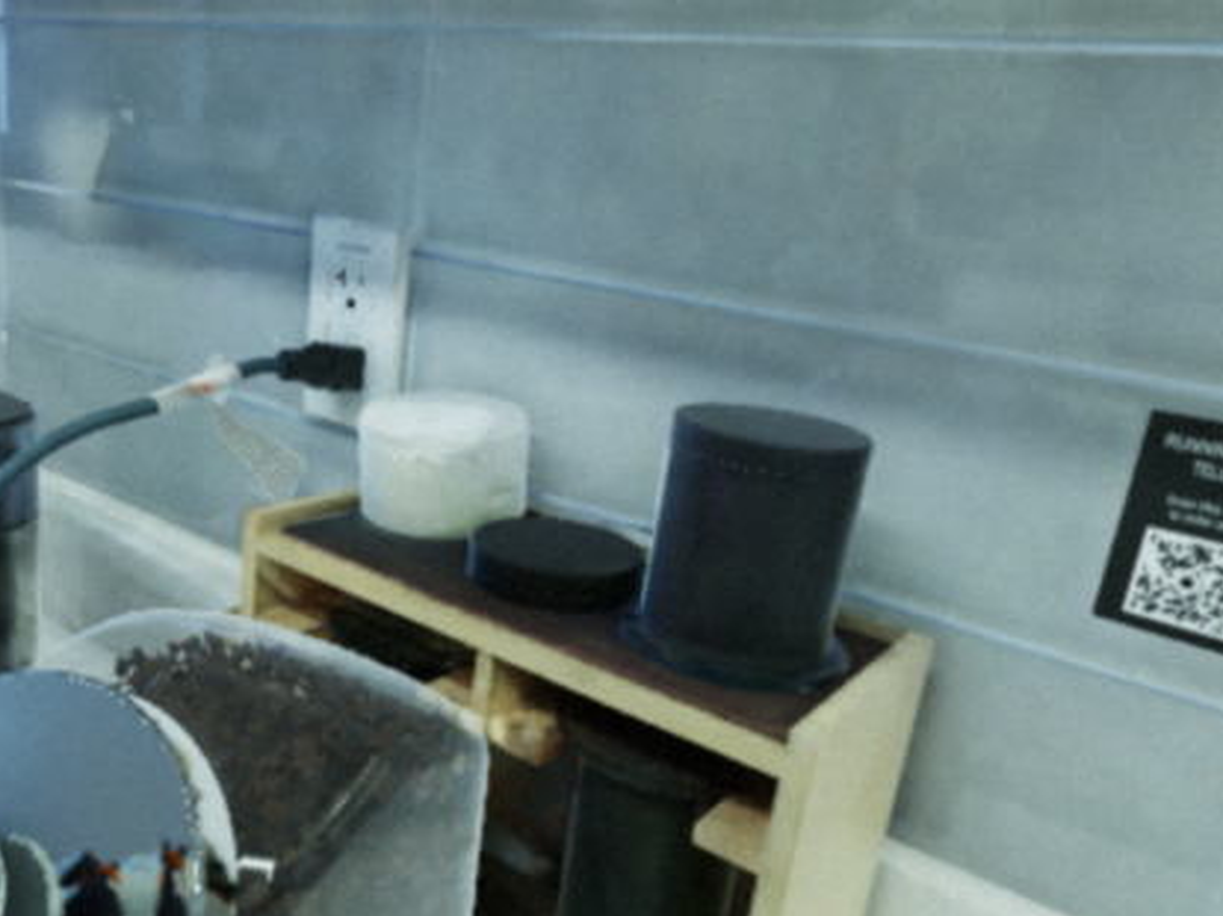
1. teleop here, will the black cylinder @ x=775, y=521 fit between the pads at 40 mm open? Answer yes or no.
no
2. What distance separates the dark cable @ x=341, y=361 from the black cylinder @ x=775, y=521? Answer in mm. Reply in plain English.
It's about 288 mm.
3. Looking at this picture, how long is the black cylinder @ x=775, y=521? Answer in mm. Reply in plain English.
100 mm, roughly.
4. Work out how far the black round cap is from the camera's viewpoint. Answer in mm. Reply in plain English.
That's 393 mm.
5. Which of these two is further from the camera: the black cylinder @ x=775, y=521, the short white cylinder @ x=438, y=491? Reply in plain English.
Probably the short white cylinder.
